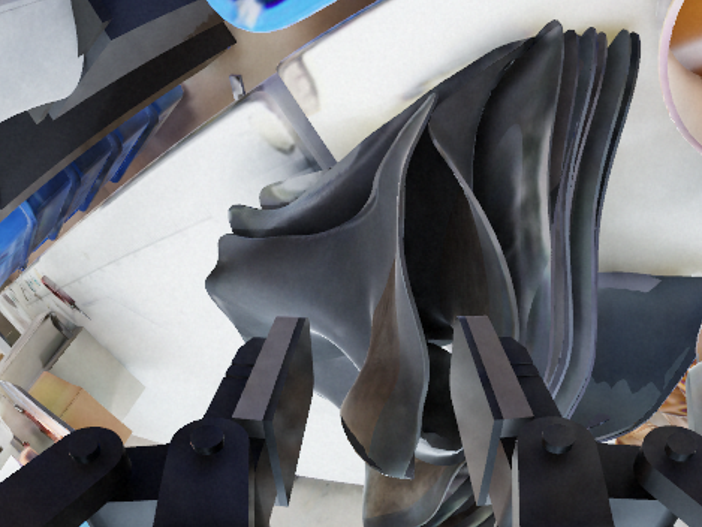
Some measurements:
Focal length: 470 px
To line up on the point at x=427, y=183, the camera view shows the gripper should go up.
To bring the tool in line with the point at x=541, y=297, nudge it right.
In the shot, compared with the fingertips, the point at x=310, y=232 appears higher.
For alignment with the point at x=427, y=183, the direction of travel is right.
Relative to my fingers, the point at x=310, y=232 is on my left.
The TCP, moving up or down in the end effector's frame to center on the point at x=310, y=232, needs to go 0.02 m down.
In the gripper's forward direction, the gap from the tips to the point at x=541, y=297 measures 0.04 m.
